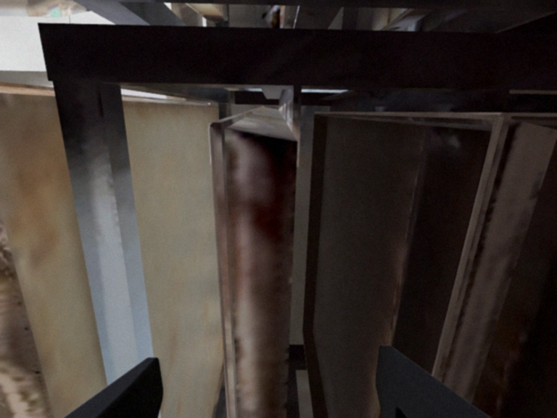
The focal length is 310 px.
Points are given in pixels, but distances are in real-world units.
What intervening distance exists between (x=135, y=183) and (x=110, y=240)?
67mm

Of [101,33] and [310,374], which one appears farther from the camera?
[310,374]

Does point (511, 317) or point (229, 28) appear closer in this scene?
point (229, 28)

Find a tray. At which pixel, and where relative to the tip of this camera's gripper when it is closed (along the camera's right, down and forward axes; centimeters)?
(257, 287), offset (-0.4, -2.0, 1.3)

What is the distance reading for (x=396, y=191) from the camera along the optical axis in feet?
0.743

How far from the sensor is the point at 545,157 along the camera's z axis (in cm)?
10.2

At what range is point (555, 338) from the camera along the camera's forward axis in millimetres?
193

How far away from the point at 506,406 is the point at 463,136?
215 millimetres

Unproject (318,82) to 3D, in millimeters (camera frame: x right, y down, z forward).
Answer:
(16, -50, 123)

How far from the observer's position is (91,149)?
0.131 meters

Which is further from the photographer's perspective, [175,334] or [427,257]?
[175,334]

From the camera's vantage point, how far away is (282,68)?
0.400ft

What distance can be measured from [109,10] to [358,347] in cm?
33.1

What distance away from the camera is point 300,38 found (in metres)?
0.119

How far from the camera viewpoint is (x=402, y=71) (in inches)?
4.83

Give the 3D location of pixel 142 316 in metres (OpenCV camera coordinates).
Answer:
(-0.072, 0.057, 0.168)

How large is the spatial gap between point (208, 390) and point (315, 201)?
1.121ft

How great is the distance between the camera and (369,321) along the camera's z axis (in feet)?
0.935
